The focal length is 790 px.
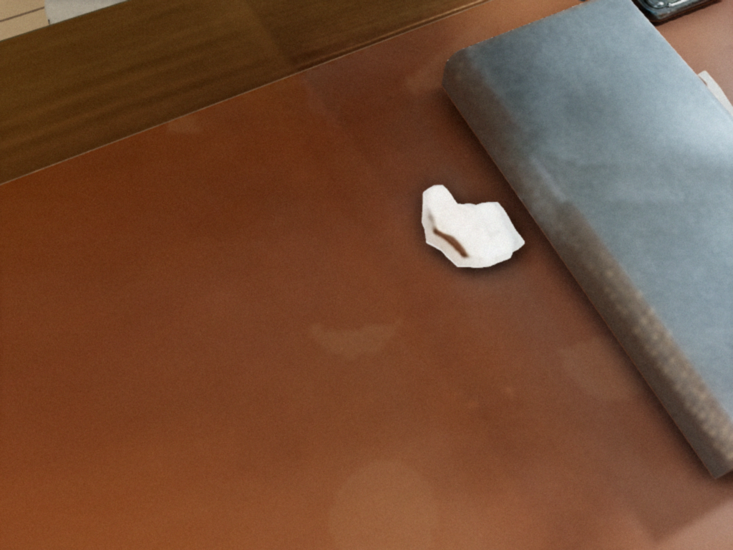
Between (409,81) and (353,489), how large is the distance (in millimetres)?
189

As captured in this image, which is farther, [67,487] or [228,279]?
[228,279]

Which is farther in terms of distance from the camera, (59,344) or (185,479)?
(59,344)

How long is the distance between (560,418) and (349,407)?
0.261 feet

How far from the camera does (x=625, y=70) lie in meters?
0.34

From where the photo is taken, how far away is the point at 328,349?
0.30 metres

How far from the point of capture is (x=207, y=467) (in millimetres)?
284

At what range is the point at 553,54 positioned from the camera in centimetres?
34.0

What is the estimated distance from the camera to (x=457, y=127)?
13.99 inches

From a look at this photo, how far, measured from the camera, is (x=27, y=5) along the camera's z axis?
1.38 metres

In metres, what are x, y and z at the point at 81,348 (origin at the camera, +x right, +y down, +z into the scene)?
(-0.110, 0.028, 0.303)

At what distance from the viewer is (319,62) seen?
37.3 centimetres

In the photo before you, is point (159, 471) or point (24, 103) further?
point (24, 103)

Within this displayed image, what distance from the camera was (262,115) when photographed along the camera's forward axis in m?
0.36

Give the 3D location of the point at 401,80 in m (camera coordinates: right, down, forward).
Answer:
(0.017, -0.091, 0.367)

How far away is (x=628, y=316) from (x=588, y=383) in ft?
0.10

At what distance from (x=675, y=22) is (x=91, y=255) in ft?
0.97
